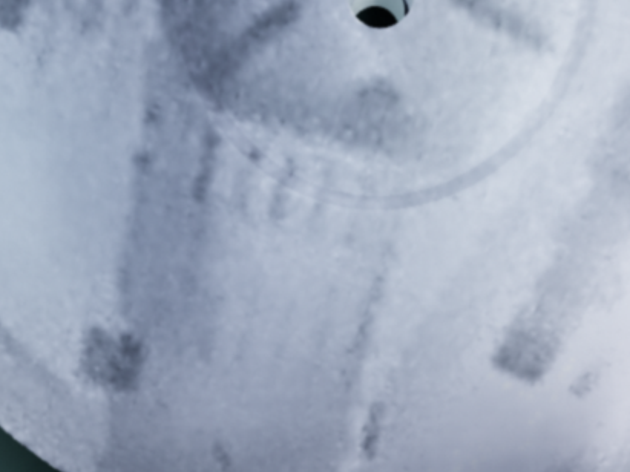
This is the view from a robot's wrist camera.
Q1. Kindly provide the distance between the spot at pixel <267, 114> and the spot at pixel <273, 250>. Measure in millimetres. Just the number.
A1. 19

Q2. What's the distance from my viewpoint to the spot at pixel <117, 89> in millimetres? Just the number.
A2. 78

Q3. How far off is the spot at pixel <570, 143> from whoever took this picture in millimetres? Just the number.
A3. 71

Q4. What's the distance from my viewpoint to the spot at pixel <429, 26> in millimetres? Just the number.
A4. 74

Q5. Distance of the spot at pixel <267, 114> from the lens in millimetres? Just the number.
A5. 76

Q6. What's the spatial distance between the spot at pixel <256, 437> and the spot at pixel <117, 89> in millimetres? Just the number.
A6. 55

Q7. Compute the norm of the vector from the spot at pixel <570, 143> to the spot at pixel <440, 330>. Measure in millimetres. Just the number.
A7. 31

